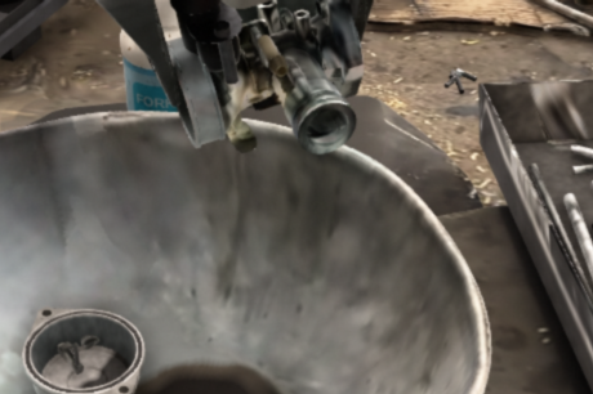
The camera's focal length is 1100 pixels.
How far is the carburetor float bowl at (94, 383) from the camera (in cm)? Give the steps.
True span ≈ 5.5 cm
Opposite edges: (22, 353), (140, 370)
Span in pixels = √((140 − 22)² + (370 − 353)²) = 119 px
Depth = focal length × true span / span in pixels = 1100 × 5.5 / 119 = 50.8 cm
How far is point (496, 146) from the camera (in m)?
0.660
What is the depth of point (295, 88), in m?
0.409
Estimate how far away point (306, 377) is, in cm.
52.2
